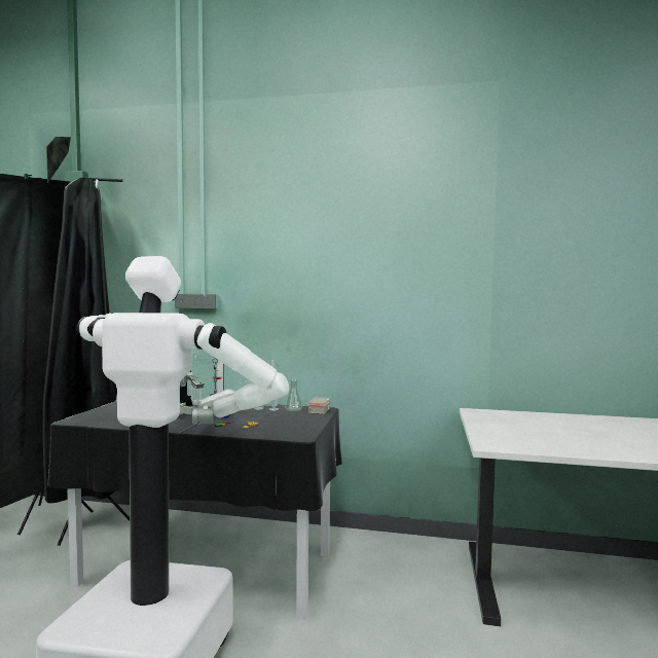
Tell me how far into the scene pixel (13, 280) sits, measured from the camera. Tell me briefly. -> It's 2.48m away.
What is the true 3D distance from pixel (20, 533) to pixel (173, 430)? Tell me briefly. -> It's about 1.37m.
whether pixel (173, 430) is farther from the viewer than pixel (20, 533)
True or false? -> False
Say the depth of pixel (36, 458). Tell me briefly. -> Depth: 2.65m.
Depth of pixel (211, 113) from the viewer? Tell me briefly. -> Approximately 2.71m.
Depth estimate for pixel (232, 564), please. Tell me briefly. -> Maybe 2.33m.
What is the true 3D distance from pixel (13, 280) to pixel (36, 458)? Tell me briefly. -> Roughly 0.98m.
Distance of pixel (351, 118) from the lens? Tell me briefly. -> Depth: 2.56m.
